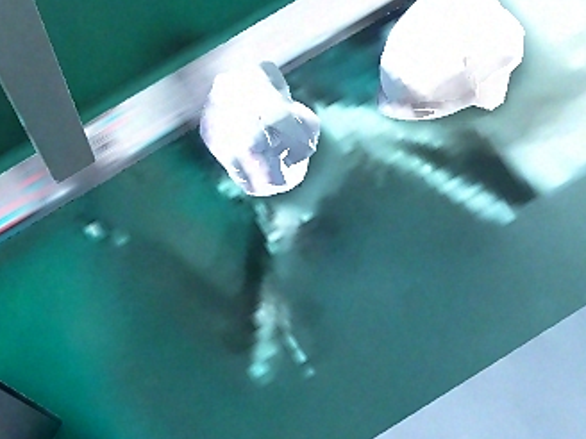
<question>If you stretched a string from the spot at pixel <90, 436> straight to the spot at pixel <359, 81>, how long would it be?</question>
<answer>Approximately 37 centimetres.</answer>
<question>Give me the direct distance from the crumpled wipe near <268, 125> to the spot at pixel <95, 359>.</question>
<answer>Approximately 24 centimetres.</answer>
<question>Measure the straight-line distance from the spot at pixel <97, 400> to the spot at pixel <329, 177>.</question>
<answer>Approximately 26 centimetres.</answer>
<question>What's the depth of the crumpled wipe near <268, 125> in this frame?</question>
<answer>Approximately 128 centimetres.</answer>
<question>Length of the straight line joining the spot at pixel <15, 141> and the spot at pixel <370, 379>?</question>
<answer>Approximately 35 centimetres.</answer>
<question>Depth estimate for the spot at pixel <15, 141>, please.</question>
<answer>Approximately 130 centimetres.</answer>
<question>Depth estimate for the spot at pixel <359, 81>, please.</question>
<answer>Approximately 132 centimetres.</answer>
